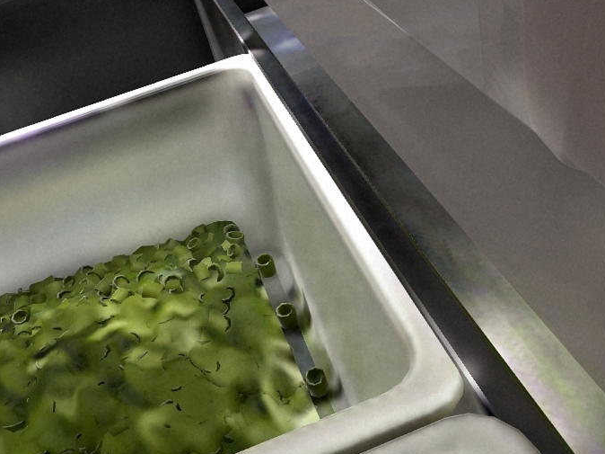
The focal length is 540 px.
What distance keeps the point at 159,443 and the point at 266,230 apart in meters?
0.071

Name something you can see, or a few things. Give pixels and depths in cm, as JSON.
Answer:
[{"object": "chopped spring onions", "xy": [64, 378], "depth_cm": 12.8}]

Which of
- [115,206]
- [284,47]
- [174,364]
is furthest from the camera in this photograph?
[284,47]

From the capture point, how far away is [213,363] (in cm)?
13.0

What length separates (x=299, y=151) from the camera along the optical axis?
0.107 metres

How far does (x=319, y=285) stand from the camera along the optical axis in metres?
0.127

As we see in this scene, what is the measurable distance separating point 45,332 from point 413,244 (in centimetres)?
10.2

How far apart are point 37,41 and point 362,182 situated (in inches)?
7.74

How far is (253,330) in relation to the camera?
0.451ft

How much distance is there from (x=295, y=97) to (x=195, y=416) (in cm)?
7.6

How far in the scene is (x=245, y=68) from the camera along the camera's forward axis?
13.6 cm

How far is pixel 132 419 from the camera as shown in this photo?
0.398 feet

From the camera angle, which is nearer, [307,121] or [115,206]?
[307,121]

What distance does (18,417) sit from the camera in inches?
4.87

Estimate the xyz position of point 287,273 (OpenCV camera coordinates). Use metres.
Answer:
(-0.005, 0.014, 0.168)

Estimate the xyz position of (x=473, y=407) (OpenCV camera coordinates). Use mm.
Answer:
(21, 22, 68)

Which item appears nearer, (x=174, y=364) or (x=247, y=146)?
(x=174, y=364)

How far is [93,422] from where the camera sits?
12.0 cm
